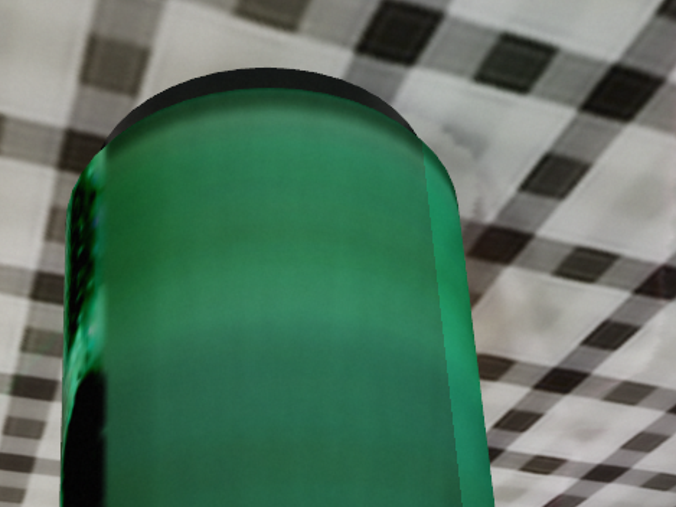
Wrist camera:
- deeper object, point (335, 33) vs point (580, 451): Point (580, 451)
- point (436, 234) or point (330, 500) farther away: Point (436, 234)
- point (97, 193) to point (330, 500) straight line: 47 mm
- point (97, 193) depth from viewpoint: 109 mm
